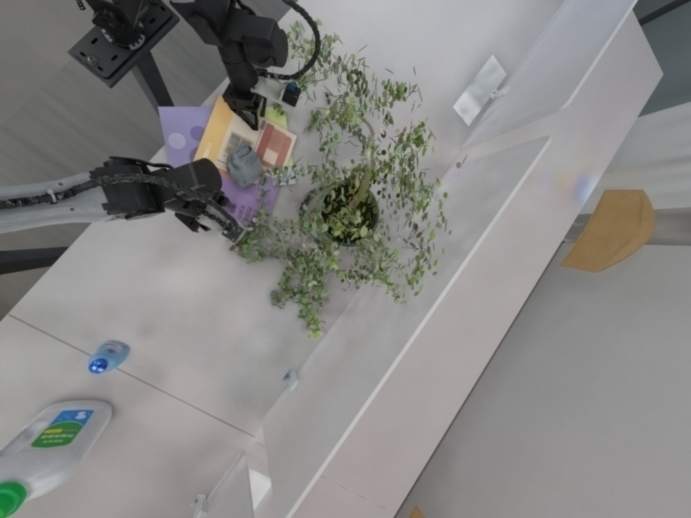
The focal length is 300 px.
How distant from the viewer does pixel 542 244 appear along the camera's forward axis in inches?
42.94

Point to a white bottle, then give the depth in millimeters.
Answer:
(58, 448), 506 millimeters

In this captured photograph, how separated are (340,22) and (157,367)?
3.115 ft

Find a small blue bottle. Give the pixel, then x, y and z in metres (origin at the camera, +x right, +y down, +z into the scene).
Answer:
(113, 347), at (-0.476, 0.182, 0.622)

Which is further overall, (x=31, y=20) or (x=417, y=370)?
(x=31, y=20)

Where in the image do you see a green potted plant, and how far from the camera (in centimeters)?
(356, 218), 53.2 centimeters

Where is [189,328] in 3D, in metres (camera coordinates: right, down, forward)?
(-0.362, 0.161, 0.707)

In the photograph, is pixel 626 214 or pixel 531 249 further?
pixel 626 214

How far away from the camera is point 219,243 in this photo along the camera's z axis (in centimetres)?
71.6

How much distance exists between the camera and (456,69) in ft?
2.98

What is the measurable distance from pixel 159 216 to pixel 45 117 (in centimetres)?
97.0

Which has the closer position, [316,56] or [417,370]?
[316,56]

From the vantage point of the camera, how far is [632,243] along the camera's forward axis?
1350 mm

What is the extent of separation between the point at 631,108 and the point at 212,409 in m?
1.81

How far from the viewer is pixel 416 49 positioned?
2.815ft

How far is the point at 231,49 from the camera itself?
0.54 meters

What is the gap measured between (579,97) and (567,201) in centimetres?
37.4

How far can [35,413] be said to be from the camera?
2.031 ft

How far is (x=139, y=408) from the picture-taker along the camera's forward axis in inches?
26.91

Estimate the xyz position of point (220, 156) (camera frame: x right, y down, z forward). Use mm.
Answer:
(-286, -235, 695)
